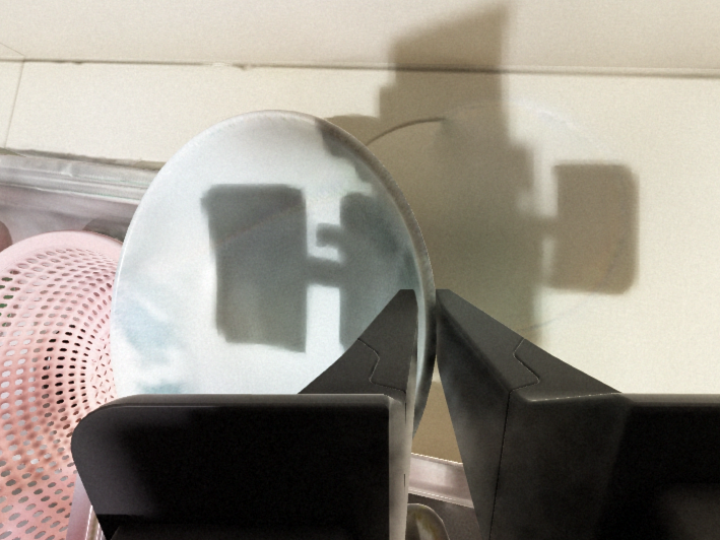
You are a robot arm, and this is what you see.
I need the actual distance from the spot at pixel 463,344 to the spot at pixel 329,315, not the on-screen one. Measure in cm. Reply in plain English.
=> 8.8 centimeters
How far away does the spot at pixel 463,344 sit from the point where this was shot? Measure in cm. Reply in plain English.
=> I'd say 7.6 centimeters.
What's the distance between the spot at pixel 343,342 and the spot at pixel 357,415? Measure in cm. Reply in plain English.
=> approx 12.1 centimeters
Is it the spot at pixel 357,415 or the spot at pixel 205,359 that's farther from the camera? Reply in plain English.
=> The spot at pixel 205,359 is the farther one.
